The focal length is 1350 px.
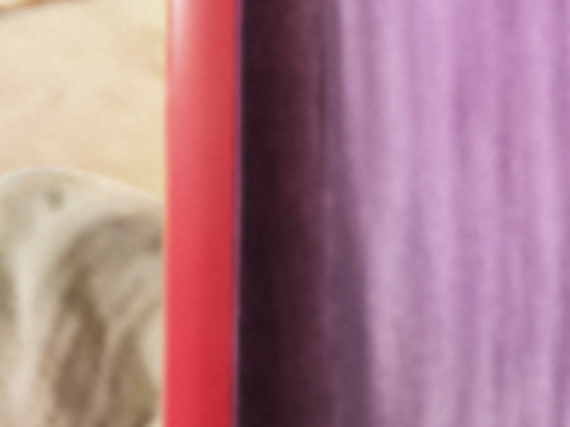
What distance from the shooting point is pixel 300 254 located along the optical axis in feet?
0.372

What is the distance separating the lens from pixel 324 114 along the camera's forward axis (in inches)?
4.50

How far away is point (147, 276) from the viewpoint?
285mm

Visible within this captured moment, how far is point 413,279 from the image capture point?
0.375 ft

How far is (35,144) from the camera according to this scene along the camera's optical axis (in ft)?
1.035

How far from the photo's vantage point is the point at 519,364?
0.116 metres

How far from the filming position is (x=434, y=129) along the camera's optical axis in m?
0.115

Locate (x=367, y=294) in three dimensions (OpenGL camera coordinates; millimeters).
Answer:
(7, -7, -114)

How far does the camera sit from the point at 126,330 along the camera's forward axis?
280 millimetres

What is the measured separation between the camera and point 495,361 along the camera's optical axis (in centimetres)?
11.6
